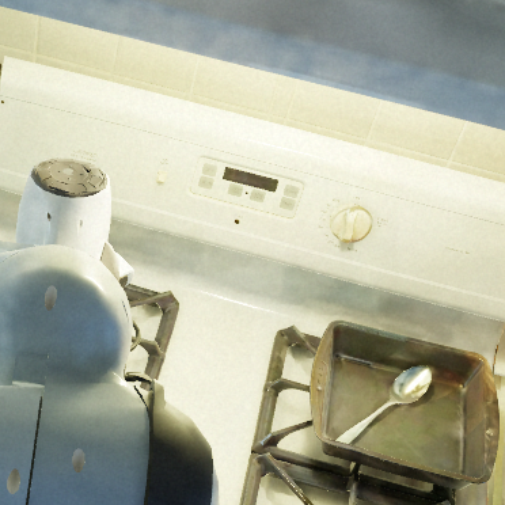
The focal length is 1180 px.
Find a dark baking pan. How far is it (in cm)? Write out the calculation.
Location: (426, 447)
Edges: (309, 383), (499, 429)
Size in the image = √((499 − 309)² + (429 − 383)²) = 195 px
True size ≈ 24.1 cm
Distance = focal length × true size ÷ size in the image = 1180 × 24.1 ÷ 195 = 145.8 cm
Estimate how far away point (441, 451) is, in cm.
150.3
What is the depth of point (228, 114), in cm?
153.5
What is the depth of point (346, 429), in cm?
151.1
